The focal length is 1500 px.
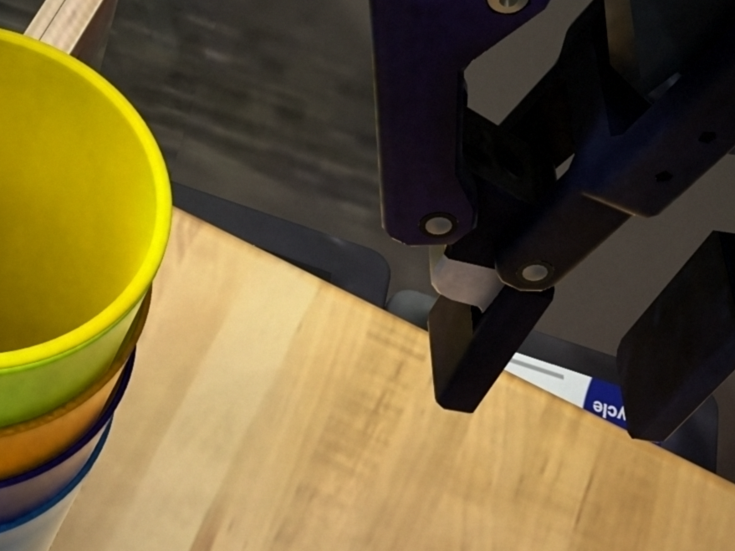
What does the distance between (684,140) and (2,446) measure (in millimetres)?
176

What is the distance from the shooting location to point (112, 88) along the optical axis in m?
0.332

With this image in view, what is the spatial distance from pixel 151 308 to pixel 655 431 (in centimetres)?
33.8

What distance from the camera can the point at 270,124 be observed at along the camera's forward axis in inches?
74.39

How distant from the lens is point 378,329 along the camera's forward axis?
608 millimetres

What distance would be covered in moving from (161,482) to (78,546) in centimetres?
4.0

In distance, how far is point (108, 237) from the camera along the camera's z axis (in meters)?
0.354

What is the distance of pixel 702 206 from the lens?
204.4cm

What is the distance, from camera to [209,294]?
0.593 meters

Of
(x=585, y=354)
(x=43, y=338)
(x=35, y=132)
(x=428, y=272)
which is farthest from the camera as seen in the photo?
(x=428, y=272)

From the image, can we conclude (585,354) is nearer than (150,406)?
No

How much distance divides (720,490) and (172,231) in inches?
9.77

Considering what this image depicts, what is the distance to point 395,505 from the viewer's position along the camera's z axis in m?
0.567

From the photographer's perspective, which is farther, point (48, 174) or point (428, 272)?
point (428, 272)

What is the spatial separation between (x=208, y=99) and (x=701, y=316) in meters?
1.657

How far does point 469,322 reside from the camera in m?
0.254

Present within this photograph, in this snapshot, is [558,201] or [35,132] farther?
[35,132]

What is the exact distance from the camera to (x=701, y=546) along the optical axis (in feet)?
1.964

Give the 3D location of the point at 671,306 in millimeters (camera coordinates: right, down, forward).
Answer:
(55, 6, 271)

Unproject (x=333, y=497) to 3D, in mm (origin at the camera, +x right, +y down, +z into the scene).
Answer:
(-13, 83, 561)

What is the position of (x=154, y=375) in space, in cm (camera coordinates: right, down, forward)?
(-8.1, 3.8, 56.6)

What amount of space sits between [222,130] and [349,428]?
1.316 m

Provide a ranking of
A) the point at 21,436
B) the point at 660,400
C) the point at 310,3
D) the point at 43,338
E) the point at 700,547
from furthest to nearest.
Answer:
the point at 310,3
the point at 700,547
the point at 43,338
the point at 21,436
the point at 660,400
